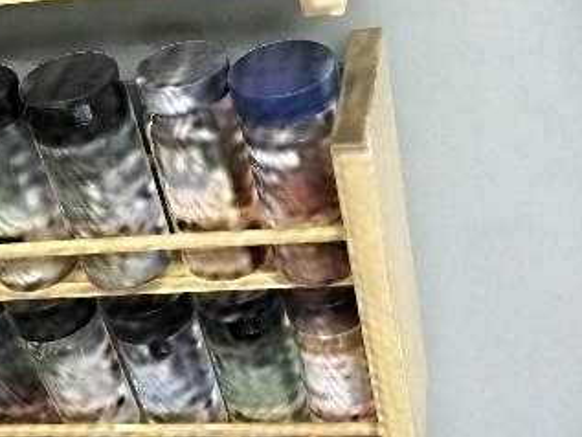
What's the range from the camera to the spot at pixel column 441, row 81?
19.4 inches
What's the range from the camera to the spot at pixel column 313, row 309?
19.3 inches
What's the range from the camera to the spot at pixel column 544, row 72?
19.0 inches
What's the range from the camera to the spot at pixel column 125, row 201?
18.4 inches
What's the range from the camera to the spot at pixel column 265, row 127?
16.8 inches
